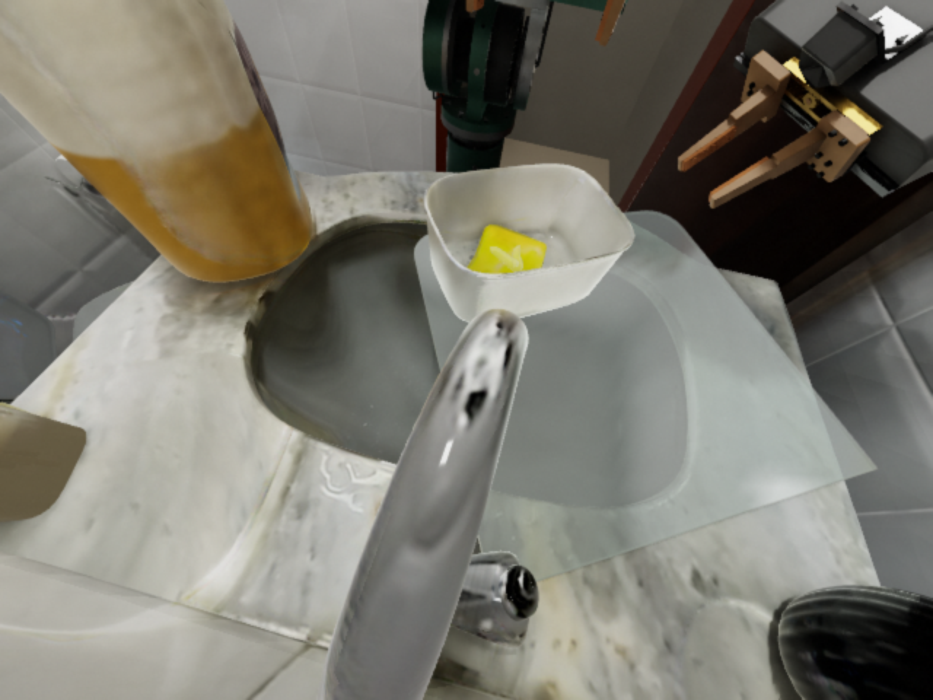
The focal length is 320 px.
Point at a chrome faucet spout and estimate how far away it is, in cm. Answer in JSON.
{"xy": [429, 573], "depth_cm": 5.1}
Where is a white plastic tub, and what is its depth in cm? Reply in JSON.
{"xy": [572, 251], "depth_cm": 38.5}
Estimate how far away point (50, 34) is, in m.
0.163
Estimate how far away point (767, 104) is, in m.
0.216
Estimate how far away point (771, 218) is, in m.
0.505
